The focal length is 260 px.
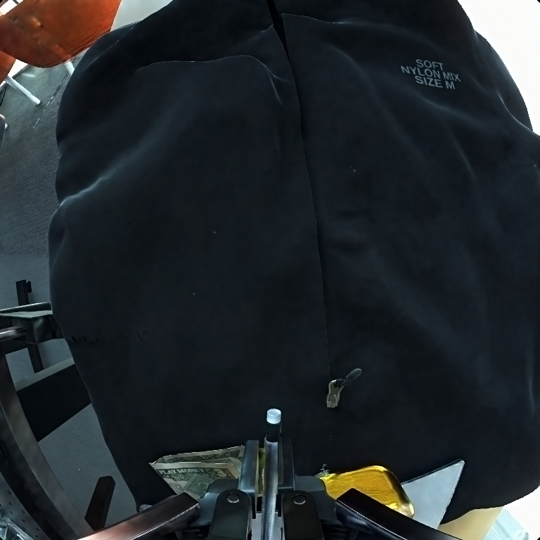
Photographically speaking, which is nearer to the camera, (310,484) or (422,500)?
(310,484)

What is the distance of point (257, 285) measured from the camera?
5.83 inches

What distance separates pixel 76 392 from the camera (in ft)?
1.003

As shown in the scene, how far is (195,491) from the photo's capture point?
0.146 m

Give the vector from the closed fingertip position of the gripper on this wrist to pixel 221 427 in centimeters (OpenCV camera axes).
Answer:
(-3.2, 1.5, 4.4)

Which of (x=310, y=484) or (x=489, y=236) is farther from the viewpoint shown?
(x=489, y=236)

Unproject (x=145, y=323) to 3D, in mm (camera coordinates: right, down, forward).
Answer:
(-75, 32, 145)

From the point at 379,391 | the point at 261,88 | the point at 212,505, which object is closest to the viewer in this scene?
the point at 212,505

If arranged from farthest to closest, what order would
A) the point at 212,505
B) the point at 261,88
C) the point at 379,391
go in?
the point at 379,391 → the point at 261,88 → the point at 212,505

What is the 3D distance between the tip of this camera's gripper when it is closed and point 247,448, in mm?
17

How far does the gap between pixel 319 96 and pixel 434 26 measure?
14.3 centimetres

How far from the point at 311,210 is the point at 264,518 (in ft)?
0.622

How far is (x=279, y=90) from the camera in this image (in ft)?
0.482

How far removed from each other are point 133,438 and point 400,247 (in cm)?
23.2

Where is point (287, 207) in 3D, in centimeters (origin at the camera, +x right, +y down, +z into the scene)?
(1.0, -3.6, 14.6)

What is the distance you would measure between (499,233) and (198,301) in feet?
0.710

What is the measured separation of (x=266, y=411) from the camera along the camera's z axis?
0.508 feet

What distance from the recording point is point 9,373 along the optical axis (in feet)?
0.359

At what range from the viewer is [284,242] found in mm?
145

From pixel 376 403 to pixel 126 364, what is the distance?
0.168 meters

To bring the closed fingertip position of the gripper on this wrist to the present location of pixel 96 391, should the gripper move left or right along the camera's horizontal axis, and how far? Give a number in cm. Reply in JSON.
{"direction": "left", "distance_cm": 12.3}

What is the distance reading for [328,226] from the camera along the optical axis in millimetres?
151

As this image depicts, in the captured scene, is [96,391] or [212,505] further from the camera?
[96,391]

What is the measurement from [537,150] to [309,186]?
0.703 ft

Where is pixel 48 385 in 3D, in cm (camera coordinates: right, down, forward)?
(-31.4, 16.4, 25.2)

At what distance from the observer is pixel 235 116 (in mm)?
134

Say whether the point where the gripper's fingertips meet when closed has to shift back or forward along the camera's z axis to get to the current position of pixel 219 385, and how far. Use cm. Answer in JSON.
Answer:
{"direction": "forward", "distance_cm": 4.1}
